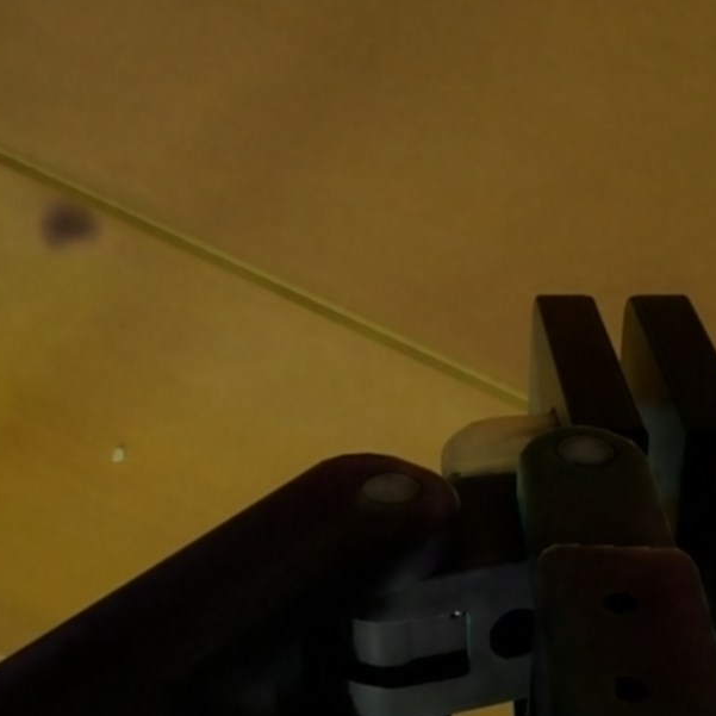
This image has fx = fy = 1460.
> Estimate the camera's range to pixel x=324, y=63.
260 mm.
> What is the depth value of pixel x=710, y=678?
92 mm.
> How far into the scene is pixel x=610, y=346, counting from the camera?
155 mm.
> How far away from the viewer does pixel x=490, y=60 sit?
258 mm.
